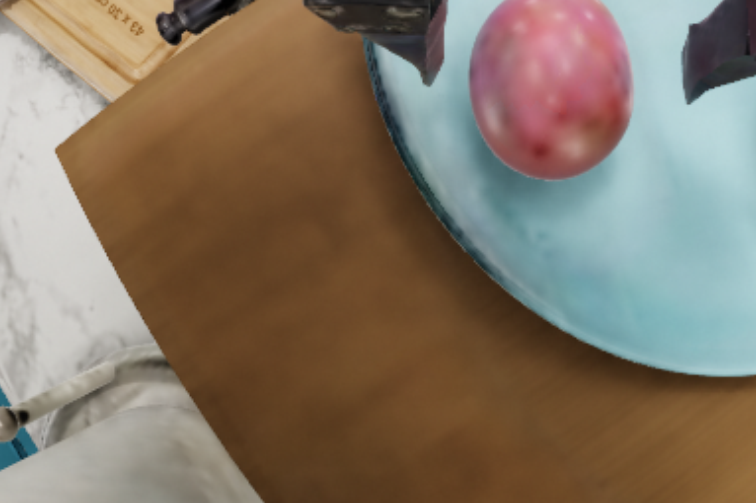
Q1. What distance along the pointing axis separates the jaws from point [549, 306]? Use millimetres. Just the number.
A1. 11

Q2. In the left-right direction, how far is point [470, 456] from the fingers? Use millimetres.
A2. left: 24

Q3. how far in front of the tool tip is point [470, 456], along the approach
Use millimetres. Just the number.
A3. 32

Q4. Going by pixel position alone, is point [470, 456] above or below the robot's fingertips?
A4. below

